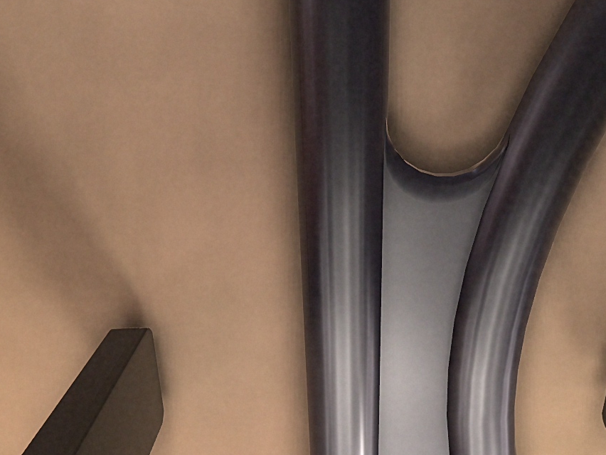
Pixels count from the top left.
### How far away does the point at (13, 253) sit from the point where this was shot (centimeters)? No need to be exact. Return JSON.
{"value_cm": 9}

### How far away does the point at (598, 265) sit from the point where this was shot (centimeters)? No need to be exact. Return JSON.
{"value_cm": 9}

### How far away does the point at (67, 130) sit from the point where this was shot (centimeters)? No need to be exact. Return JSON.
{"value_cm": 8}

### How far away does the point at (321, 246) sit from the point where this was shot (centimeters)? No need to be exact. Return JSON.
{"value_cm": 8}

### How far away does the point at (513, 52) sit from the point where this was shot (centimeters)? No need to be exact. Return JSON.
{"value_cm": 7}

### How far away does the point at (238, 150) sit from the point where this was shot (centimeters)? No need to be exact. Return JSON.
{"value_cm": 8}

